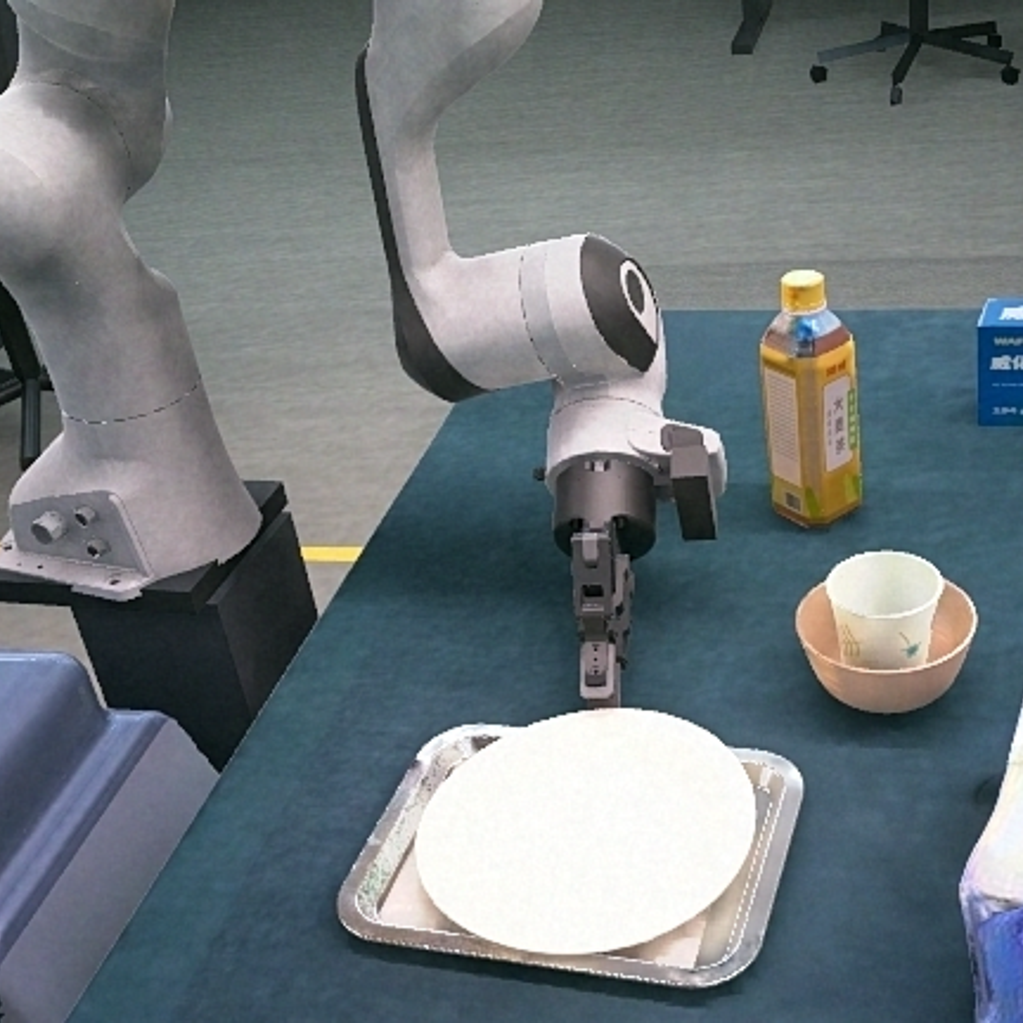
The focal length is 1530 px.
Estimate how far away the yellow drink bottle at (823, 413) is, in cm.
119.4
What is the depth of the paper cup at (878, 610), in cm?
99.5
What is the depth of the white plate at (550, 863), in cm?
92.2
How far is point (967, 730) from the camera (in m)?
1.003
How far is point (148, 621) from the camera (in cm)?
125.9
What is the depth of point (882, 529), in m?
1.218
